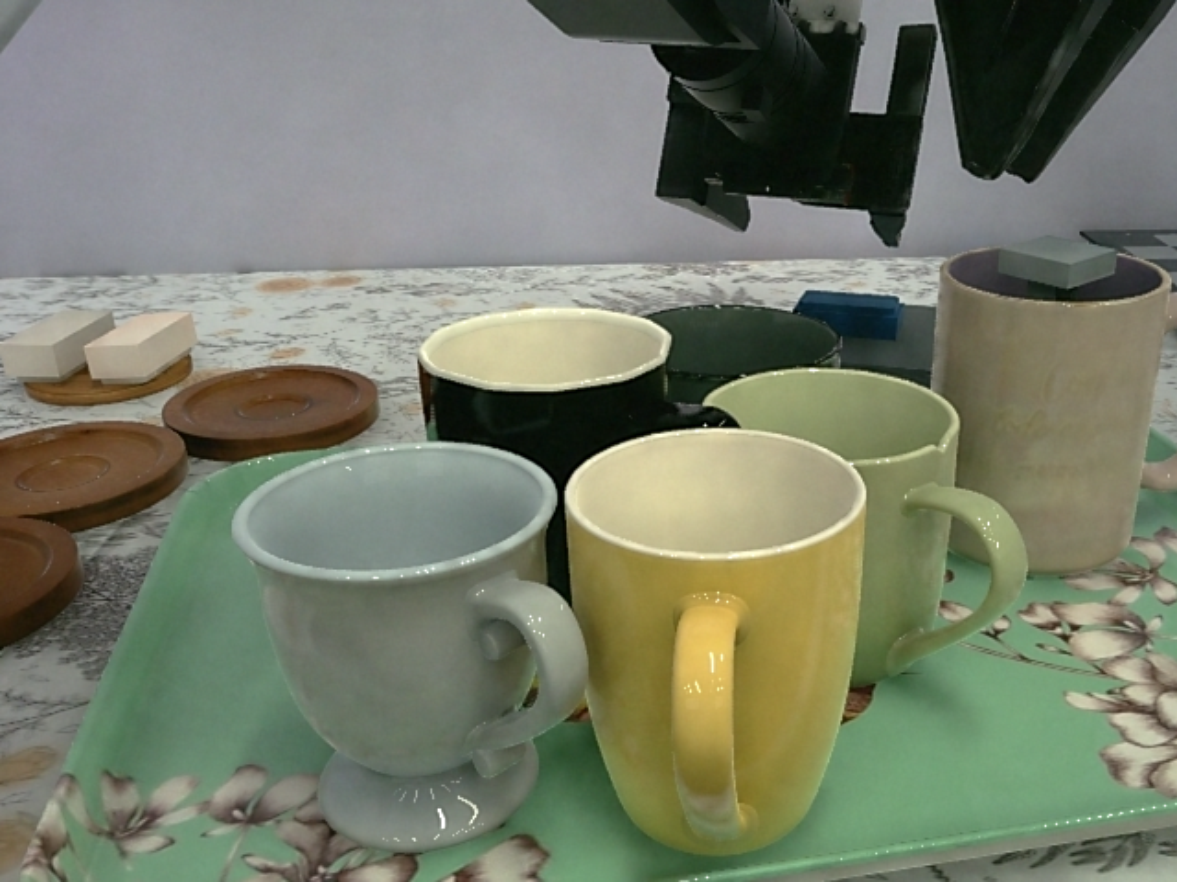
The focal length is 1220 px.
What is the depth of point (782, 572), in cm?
29.7
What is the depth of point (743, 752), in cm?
31.7
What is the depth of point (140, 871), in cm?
33.9
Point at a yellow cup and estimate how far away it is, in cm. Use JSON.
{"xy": [677, 702], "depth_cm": 26.8}
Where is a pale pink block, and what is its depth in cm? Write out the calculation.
Pixel: (140, 348)
Edge pixels: (92, 376), (192, 320)
Span in pixels = sqrt((192 - 92)**2 + (376 - 320)**2) = 115 px
Real span ~ 7.0 cm
Distance from the camera = focal length * real span / span in pixels = 1220 * 7.0 / 115 = 74.3 cm
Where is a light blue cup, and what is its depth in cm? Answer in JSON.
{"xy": [418, 686], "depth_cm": 31.6}
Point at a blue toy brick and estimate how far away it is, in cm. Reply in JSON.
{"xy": [854, 309], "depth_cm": 73.2}
